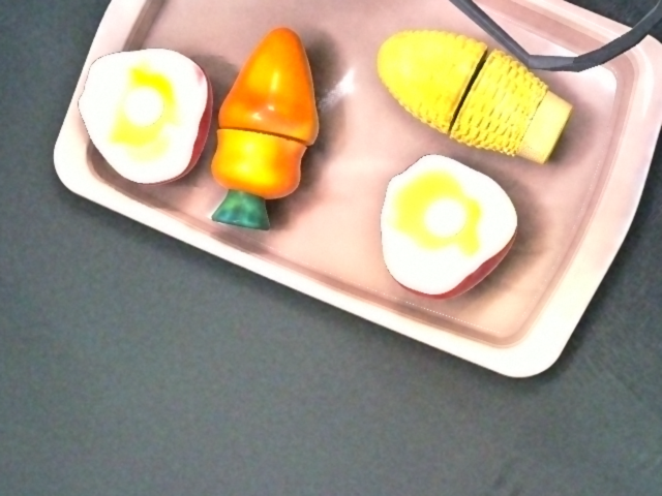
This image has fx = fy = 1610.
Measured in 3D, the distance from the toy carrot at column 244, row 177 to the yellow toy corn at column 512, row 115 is 0.104m.
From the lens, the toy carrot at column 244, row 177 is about 0.609m away.
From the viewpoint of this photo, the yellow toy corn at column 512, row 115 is 0.608m away.
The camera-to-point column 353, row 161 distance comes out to 0.642m.
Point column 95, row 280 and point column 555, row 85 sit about 0.199m from each other.
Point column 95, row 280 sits 0.640m from the camera.
